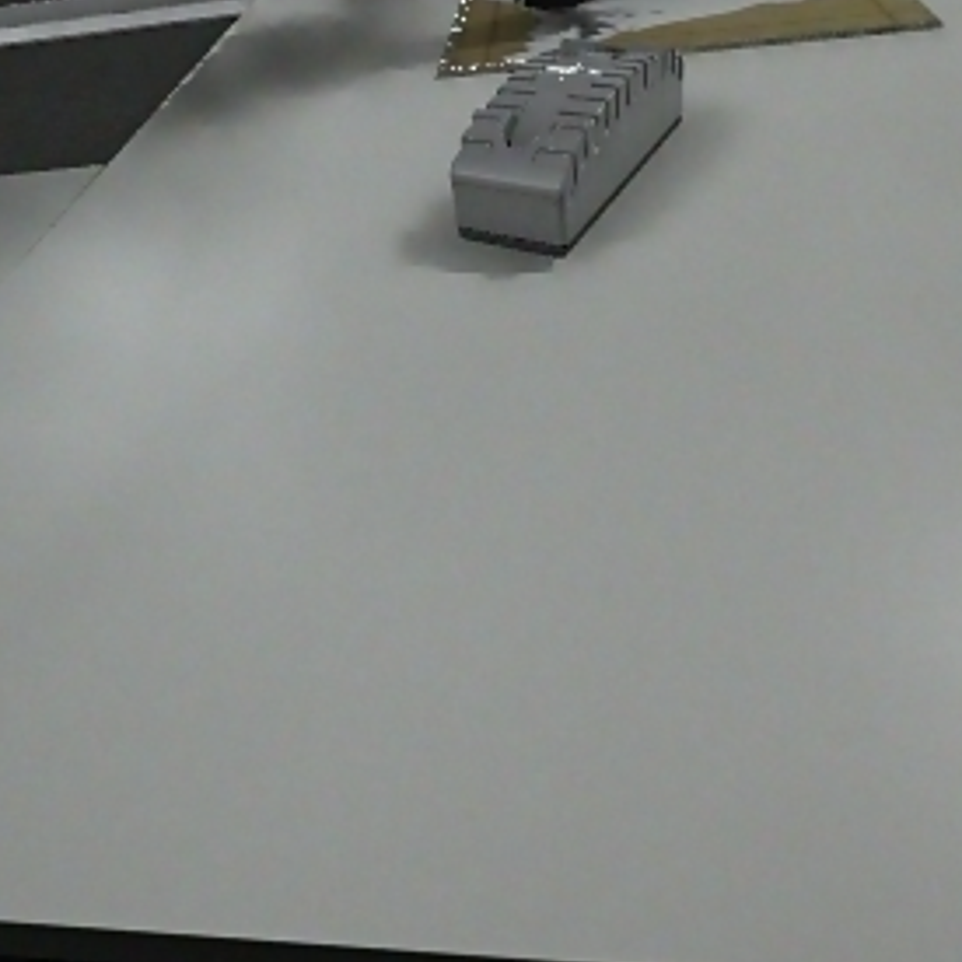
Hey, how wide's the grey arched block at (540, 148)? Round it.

3 inches, roughly.

